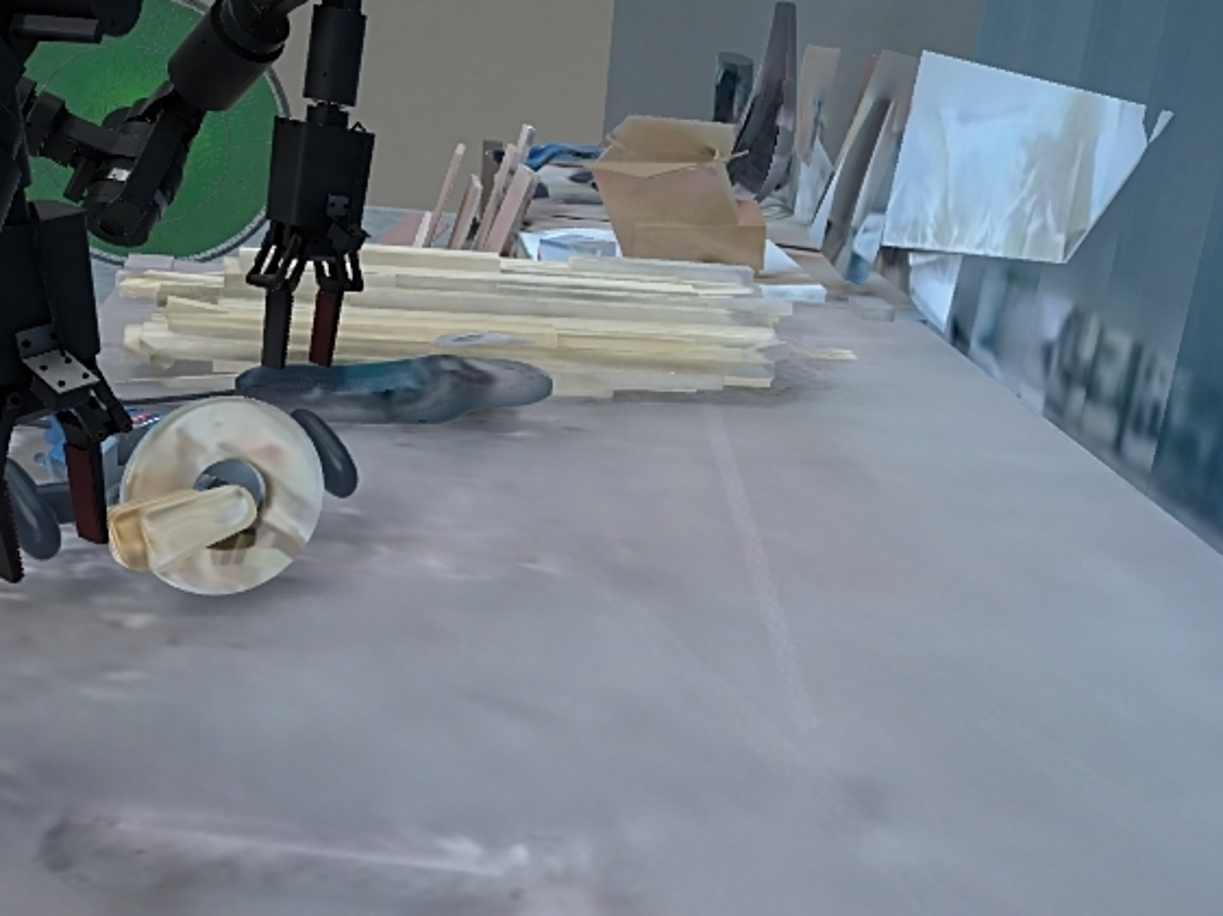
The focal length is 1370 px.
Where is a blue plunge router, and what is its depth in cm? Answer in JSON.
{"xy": [188, 510], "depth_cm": 102.9}
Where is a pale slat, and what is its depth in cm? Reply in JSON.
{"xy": [427, 279], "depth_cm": 174.8}
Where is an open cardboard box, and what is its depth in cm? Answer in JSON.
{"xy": [662, 199], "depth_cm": 230.0}
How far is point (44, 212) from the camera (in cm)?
82.8
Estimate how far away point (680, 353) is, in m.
1.772
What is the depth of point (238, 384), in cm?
148.1
